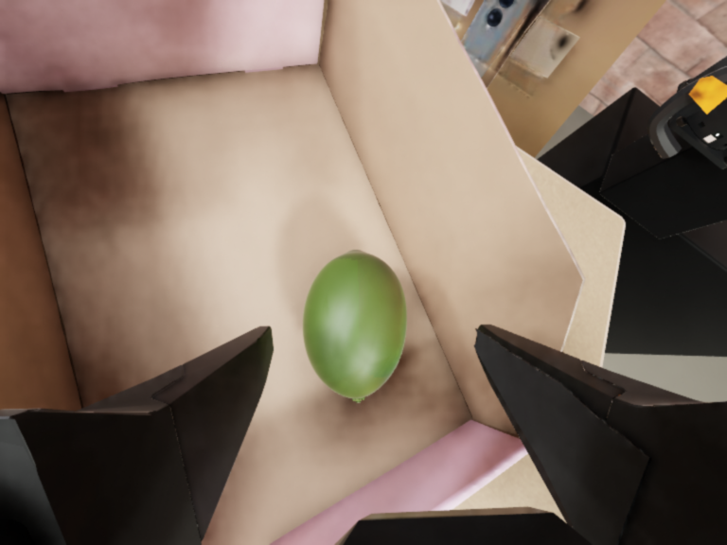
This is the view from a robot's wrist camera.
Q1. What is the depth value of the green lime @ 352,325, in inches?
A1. 5.2 in

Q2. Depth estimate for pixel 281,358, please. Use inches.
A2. 6.9 in

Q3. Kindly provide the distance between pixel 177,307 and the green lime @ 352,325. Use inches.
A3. 4.3 in

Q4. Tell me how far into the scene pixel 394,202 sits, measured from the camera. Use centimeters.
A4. 19.8 cm

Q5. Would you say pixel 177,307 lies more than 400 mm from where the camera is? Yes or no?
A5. no

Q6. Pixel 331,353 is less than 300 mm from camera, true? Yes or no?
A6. yes

